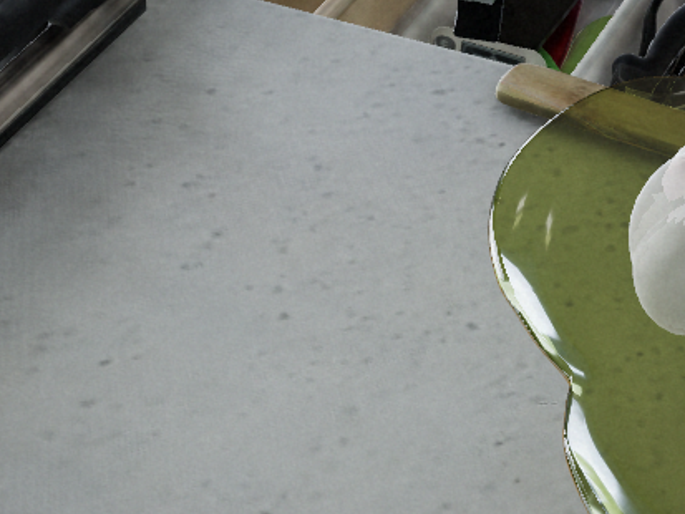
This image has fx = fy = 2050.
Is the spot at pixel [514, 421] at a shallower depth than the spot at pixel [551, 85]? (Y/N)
Y
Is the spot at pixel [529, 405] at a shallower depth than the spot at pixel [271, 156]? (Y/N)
Y
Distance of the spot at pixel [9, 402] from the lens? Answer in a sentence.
The camera is 65.5 centimetres from the spot at pixel [9, 402].
